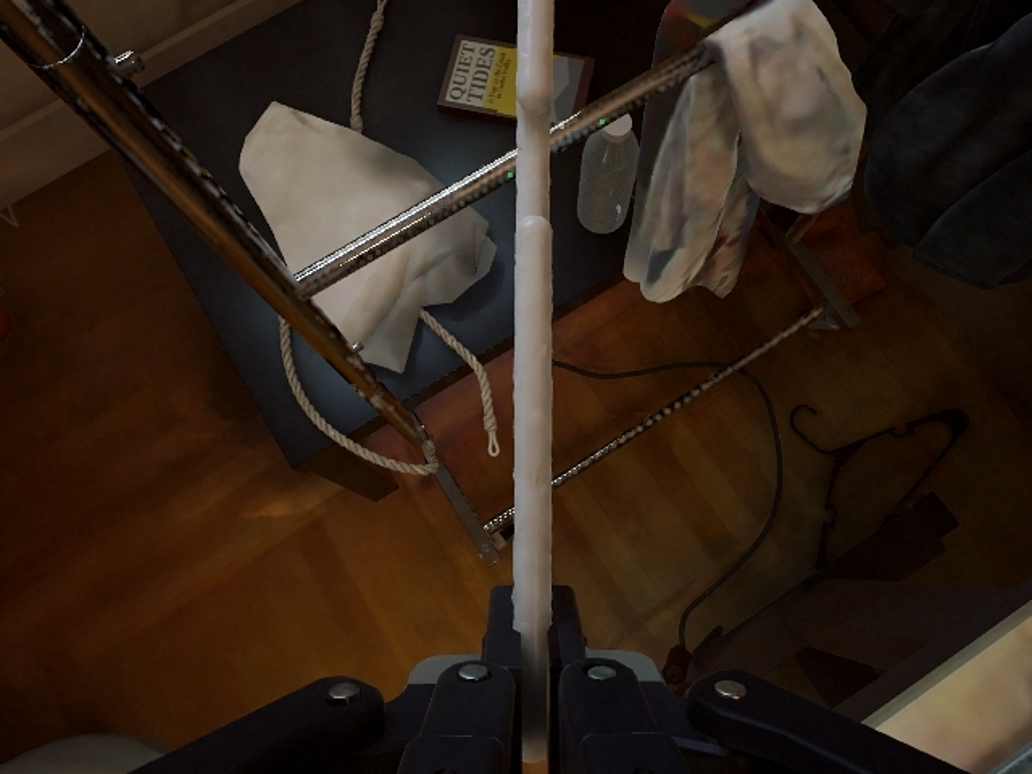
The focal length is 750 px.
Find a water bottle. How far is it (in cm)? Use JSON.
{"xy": [610, 205], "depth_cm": 83.4}
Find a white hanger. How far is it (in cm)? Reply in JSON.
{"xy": [536, 291], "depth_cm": 13.5}
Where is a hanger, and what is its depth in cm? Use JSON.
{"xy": [960, 421], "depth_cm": 129.8}
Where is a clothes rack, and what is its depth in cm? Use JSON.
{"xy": [66, 57], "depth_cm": 24.4}
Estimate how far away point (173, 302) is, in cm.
140.2
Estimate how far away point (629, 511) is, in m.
1.286
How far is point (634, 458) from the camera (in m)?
1.306
